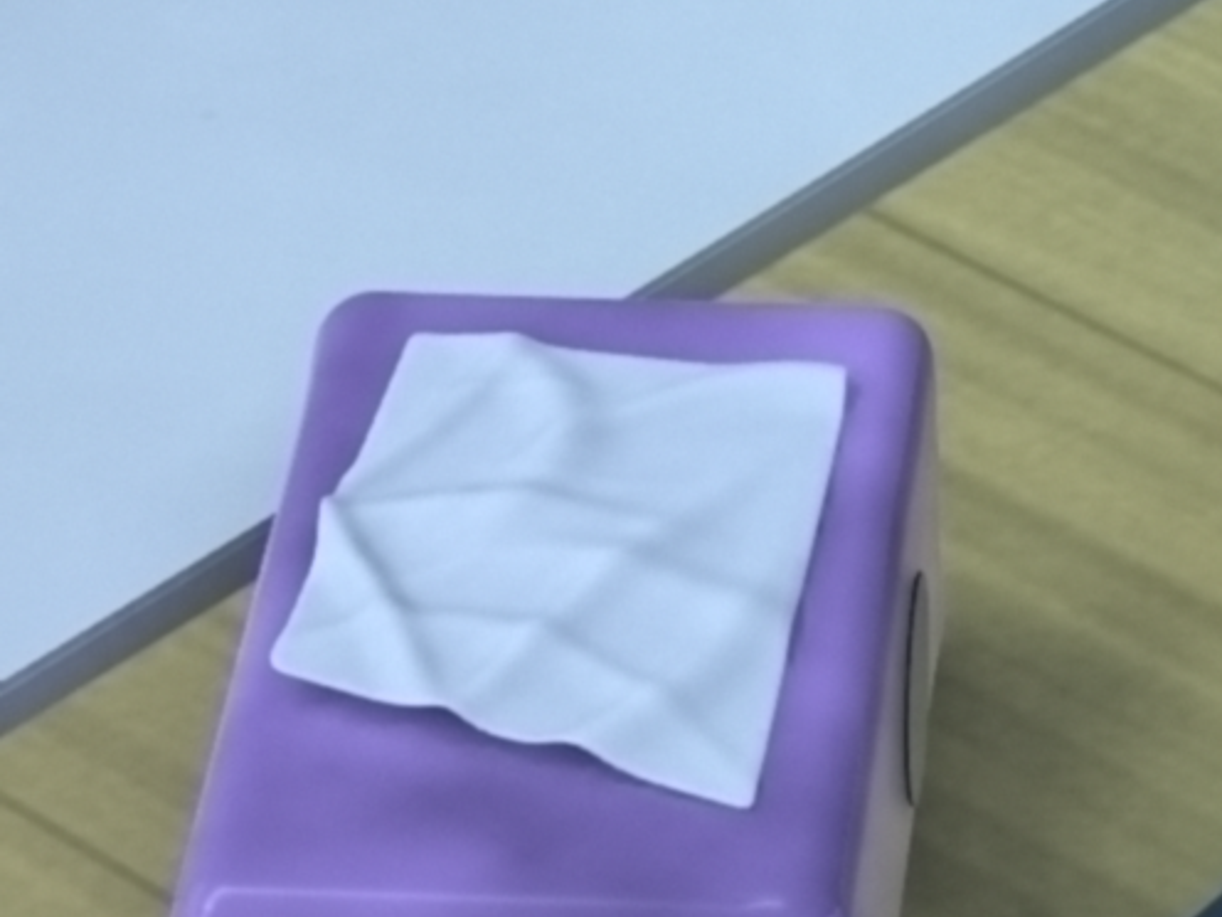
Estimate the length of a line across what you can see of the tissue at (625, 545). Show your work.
Real size ~ 6.8 cm
Edges: (345, 475), (800, 589)
Size in pixels = sqrt((800 - 345)**2 + (589 - 475)**2) = 469 px
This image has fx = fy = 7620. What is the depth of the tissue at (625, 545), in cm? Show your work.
Depth = focal length * real size / size in pixels = 7620 * 6.8 / 469 = 110.5 cm
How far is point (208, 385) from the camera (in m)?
1.20
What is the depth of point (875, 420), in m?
1.09
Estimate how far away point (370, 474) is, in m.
1.07
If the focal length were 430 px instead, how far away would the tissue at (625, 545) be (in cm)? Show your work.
Depth = focal length * real size / size in pixels = 430 * 6.8 / 469 = 6.2 cm
